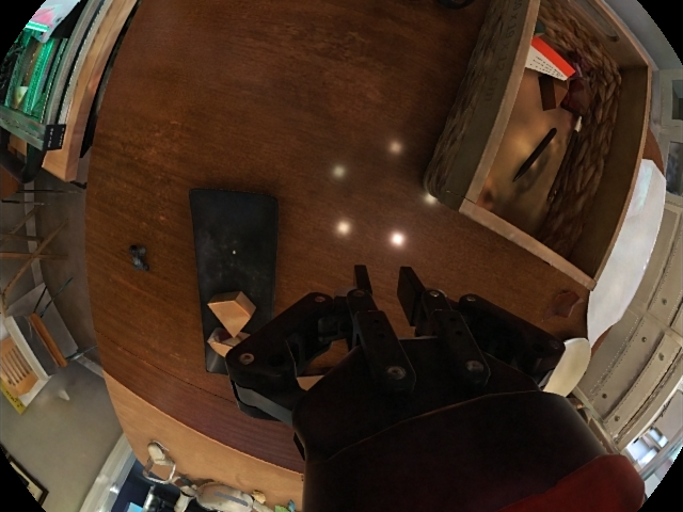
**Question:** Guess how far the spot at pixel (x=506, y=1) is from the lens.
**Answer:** That's 5.8 in.

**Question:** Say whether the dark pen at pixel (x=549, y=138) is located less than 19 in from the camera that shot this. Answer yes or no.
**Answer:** yes

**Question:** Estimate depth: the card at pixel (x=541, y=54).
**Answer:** The depth is 7.6 in.

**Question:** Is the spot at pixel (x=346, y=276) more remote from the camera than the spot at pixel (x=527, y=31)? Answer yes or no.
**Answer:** yes

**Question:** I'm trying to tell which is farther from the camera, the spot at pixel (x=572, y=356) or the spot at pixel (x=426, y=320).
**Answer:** The spot at pixel (x=572, y=356) sits farther back.

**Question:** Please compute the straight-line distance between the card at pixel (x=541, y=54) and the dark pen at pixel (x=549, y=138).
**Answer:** 4.2 in or so.

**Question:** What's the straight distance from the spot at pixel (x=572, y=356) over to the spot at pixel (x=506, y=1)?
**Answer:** It's about 22.8 in.

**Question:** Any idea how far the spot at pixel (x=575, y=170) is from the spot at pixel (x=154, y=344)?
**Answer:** I get 26.4 in.

